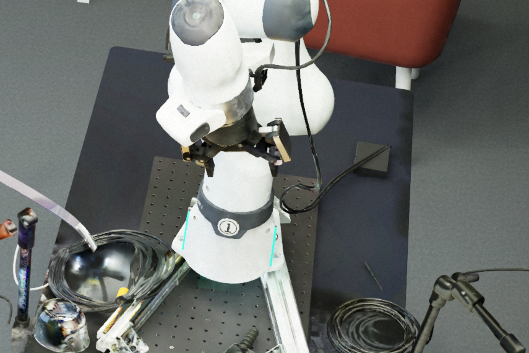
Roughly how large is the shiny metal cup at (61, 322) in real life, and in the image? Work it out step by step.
Actual size ≈ 8.6 cm
Edges: (61, 298), (61, 352)
Size in the image = 352 − 298 = 54 px
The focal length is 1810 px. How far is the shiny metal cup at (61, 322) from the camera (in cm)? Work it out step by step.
Depth = focal length × actual size ÷ size in the image = 1810 × 8.6 ÷ 54 = 288.3 cm
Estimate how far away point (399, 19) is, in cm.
437.8
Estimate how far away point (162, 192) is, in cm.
320.7
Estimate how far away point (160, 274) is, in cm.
296.4
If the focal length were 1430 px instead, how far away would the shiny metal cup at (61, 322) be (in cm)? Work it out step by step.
Depth = focal length × actual size ÷ size in the image = 1430 × 8.6 ÷ 54 = 227.7 cm
